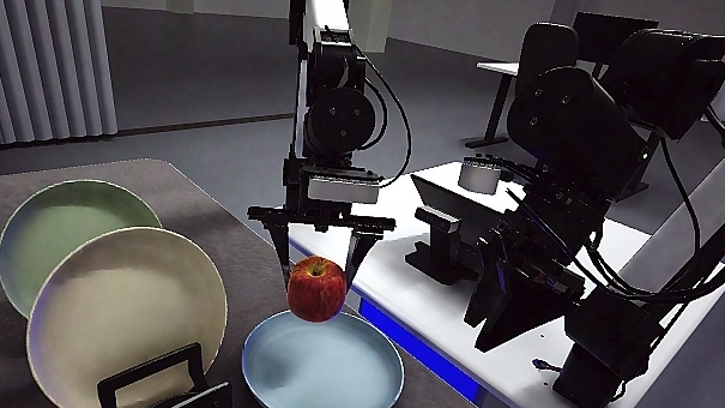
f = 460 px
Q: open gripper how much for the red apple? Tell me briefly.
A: I'd say 6.6 cm.
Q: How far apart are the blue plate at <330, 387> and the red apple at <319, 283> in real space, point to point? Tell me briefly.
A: Straight line: 13.8 cm.
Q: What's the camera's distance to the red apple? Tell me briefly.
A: That's 49.4 cm.
